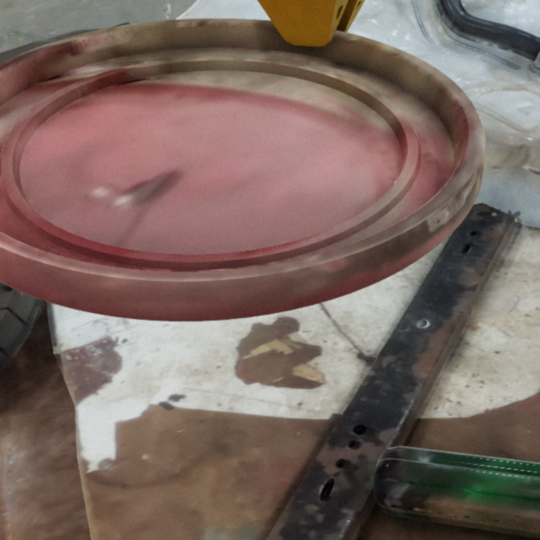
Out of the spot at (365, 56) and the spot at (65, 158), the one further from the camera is the spot at (365, 56).
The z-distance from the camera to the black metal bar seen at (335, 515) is 32 cm.
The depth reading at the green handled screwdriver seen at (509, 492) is 29 cm.
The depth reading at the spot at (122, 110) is 26 cm.
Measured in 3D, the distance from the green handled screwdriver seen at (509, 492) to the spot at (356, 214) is 13 cm.
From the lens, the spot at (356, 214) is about 21 cm away.
